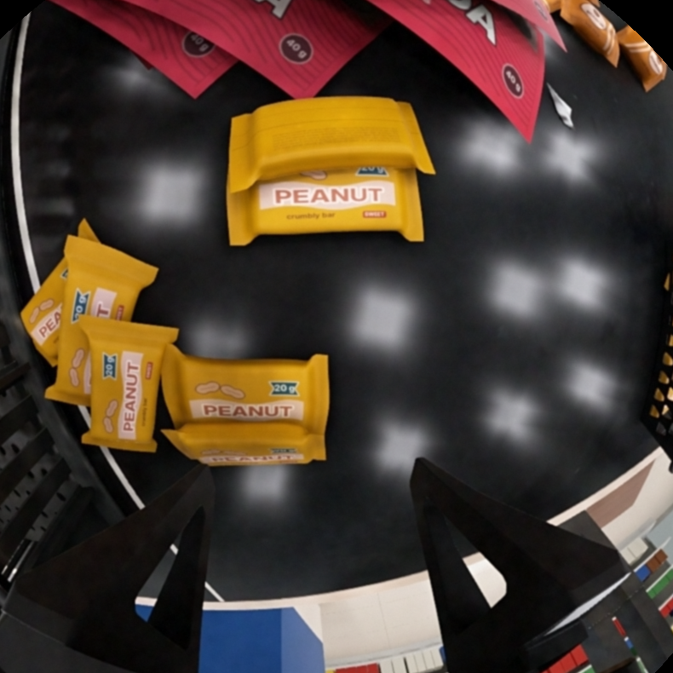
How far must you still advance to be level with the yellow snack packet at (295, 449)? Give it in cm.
~2.3 centimeters
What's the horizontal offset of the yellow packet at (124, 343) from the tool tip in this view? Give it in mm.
77 millimeters to the left
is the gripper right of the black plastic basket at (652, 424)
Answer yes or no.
no
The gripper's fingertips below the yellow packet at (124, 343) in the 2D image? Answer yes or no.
yes
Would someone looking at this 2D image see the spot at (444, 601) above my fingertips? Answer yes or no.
no
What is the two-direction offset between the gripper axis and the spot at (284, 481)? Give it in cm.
1.5 centimeters to the left / 4.8 centimeters down
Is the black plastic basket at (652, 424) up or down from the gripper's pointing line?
down
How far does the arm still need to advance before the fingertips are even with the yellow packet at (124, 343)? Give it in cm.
~3.3 centimeters
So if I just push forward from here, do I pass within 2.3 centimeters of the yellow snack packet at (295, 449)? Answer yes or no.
yes
